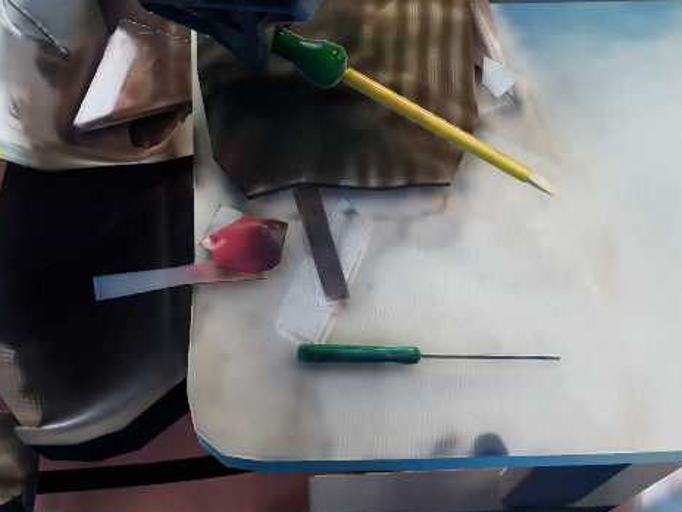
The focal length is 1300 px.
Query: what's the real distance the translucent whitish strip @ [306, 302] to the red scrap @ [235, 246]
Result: 0.042 m.
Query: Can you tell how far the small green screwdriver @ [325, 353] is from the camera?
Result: 0.594 m.
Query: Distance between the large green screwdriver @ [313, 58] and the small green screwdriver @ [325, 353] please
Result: 0.138 m.
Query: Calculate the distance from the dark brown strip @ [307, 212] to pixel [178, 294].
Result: 0.134 m.
